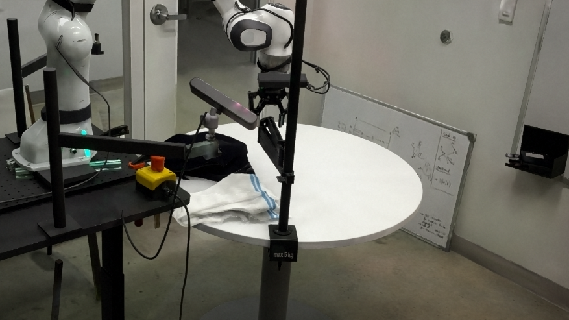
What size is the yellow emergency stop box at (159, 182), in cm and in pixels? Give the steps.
Real size ≈ 10.4 cm
Edge pixels: (135, 181), (175, 183)
Size in pixels = √((175 − 135)² + (183 − 181)²) = 40 px
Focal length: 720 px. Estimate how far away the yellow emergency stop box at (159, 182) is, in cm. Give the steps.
Distance = focal length × real size ÷ size in pixels = 720 × 10.4 ÷ 40 = 187.2 cm
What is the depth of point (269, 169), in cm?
238.6
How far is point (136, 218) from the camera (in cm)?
179.3
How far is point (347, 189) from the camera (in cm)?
228.5
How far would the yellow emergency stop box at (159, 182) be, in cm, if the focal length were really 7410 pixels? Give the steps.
Distance = focal length × real size ÷ size in pixels = 7410 × 10.4 ÷ 40 = 1926.6 cm
